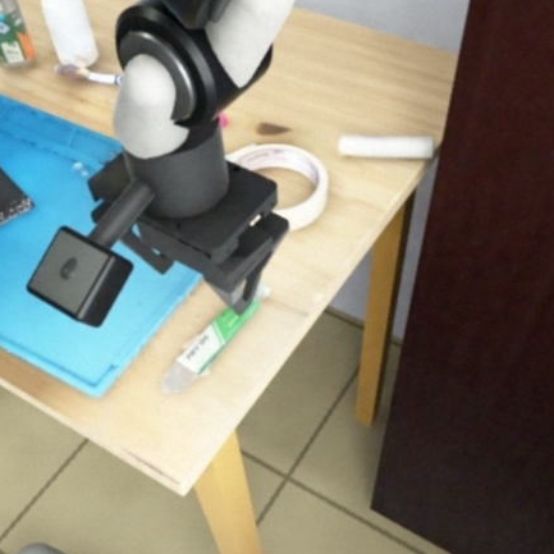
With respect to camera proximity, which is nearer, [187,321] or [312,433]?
[187,321]

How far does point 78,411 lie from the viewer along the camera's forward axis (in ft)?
1.580

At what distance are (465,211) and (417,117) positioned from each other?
0.449 feet

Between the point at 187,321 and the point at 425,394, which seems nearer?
the point at 187,321

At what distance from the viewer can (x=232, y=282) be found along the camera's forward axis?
0.384 metres

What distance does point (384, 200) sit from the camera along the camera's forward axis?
0.615 m

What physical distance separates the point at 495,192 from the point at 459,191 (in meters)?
0.034

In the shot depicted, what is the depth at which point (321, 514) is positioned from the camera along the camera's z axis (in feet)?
4.122

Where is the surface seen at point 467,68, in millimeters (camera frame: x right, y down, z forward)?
(150, -162, 519)

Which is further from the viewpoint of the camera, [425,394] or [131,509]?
[131,509]

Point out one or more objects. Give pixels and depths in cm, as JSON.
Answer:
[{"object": "clear bottle", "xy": [4, 19], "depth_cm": 73.5}, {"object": "white masking tape roll", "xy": [253, 152], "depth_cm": 63.4}, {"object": "white bottle", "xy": [62, 21], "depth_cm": 73.1}, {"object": "white cylinder", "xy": [407, 145], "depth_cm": 63.9}]

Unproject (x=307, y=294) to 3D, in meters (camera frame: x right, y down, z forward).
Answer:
(0.026, 0.016, 0.545)

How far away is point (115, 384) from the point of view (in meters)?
0.496

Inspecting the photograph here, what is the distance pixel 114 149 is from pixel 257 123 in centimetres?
15.0

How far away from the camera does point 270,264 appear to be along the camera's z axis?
56.9 centimetres

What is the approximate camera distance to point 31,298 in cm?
55.4

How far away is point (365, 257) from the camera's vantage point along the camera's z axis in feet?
4.612

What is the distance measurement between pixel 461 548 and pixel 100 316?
102.8cm
